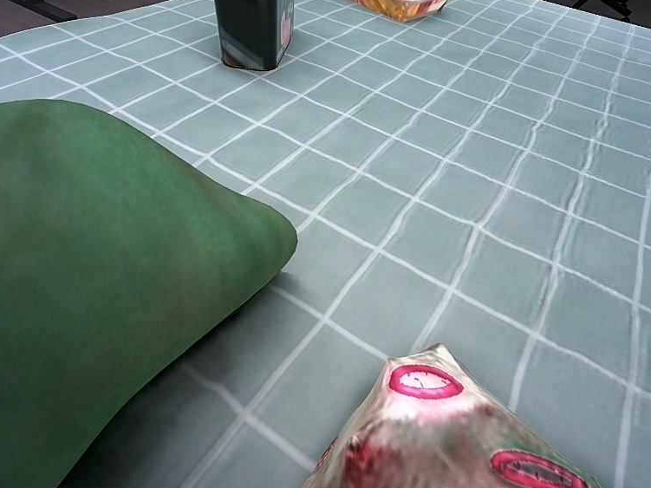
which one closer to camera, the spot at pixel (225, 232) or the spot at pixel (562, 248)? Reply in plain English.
It looks like the spot at pixel (225, 232) is nearer.

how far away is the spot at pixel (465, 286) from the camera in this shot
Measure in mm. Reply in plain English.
Somewhere near 177 mm.

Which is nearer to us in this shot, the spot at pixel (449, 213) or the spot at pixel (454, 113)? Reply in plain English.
The spot at pixel (449, 213) is closest.

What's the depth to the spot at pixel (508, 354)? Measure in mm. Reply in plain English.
About 155 mm from the camera.

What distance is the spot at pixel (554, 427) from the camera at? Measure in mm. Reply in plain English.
I'd say 137 mm.

